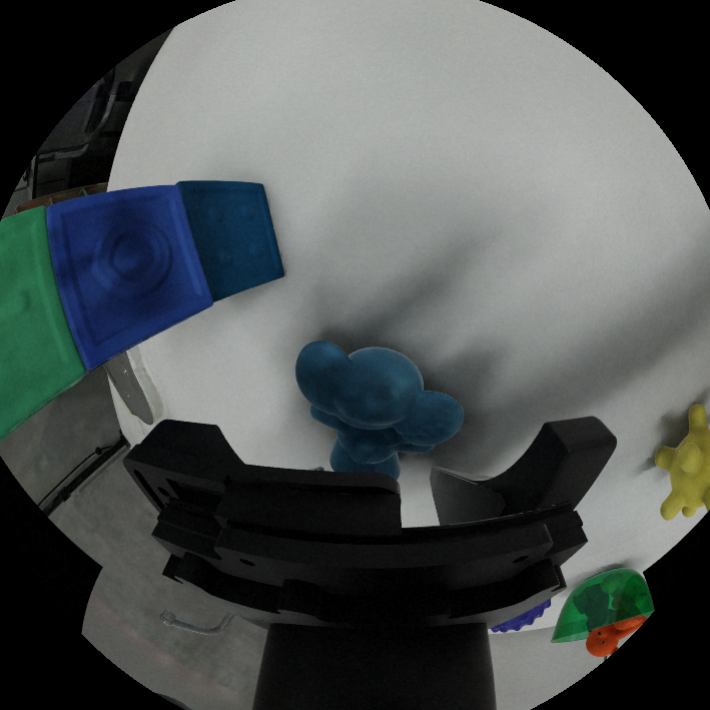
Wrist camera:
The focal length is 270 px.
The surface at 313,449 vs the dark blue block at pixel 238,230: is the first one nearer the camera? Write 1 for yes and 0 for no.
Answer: 0
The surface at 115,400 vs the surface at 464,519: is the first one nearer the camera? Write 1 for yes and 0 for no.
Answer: 0
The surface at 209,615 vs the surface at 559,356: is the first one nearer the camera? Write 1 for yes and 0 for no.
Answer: 0
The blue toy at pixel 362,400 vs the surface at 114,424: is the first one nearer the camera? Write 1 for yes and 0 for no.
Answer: 1
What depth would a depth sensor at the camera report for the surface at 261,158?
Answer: 4.3 in
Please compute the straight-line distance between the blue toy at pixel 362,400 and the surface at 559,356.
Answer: 3.8 in
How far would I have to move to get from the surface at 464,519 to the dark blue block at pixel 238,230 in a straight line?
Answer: 6.2 in
